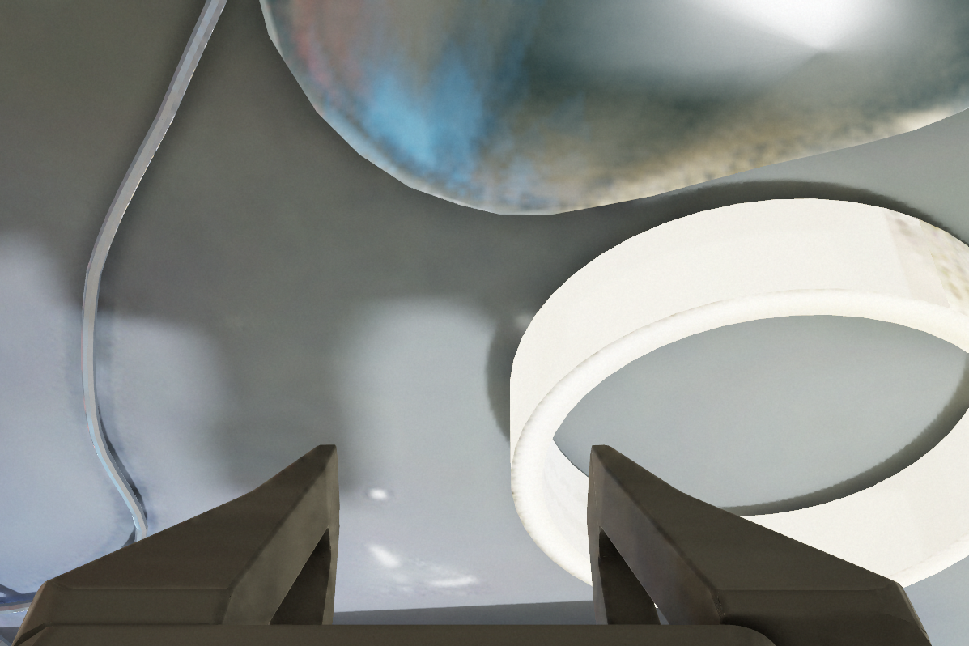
- gripper approach offset of the surface at 113,222 (mm): 16
- the surface at 915,549 up/down offset (gripper frame) (mm): down: 28
- fingertips → the surface at 680,241 (mm): 50
- tool tip to the surface at 915,549 along axis (mm): 19
- Image up/down needed from the tool axis for the surface at 113,222: up
- lateral gap from the fingertips to the surface at 915,549 (mm): right: 82
